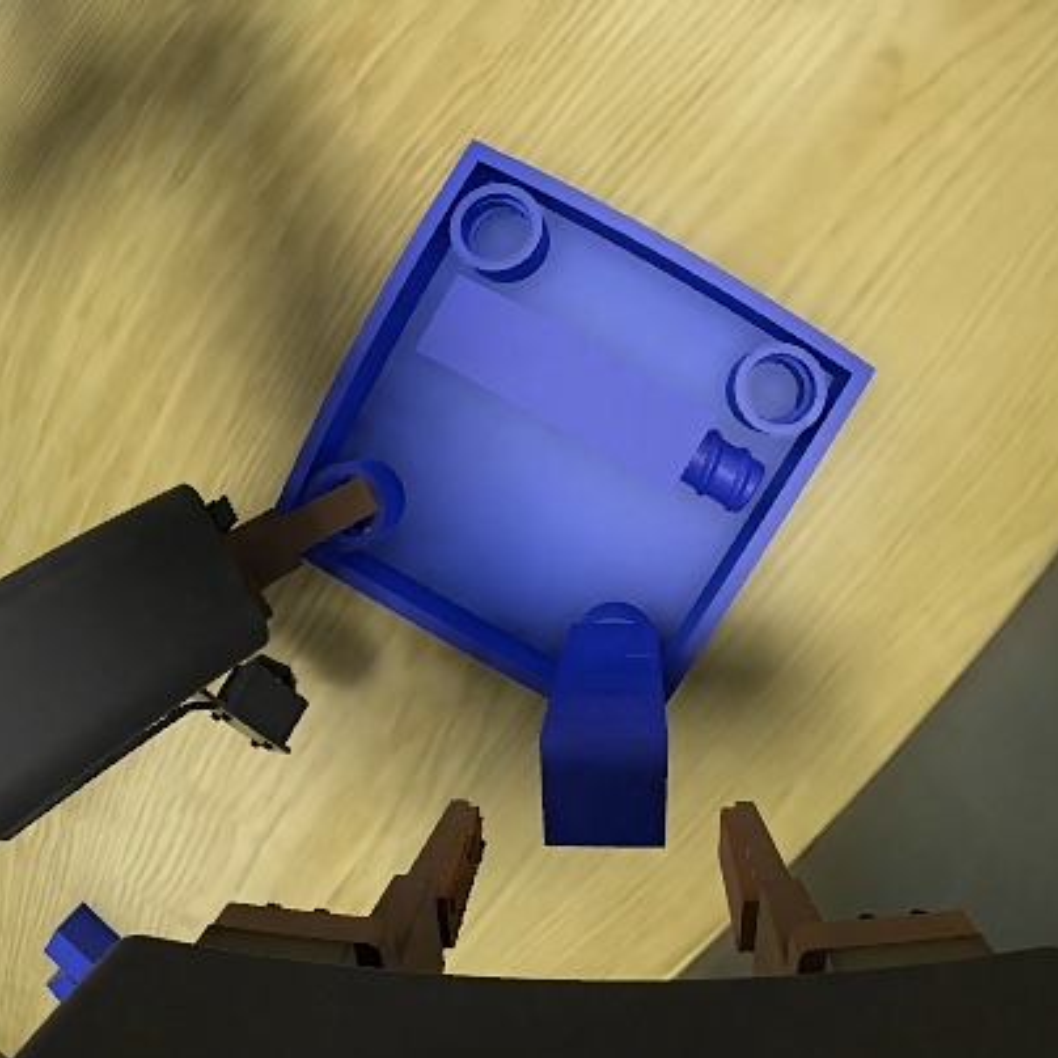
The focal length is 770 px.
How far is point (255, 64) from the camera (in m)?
0.234
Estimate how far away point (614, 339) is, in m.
0.265
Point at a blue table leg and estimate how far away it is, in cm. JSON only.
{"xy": [585, 805], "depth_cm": 17.7}
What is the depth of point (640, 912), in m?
0.336
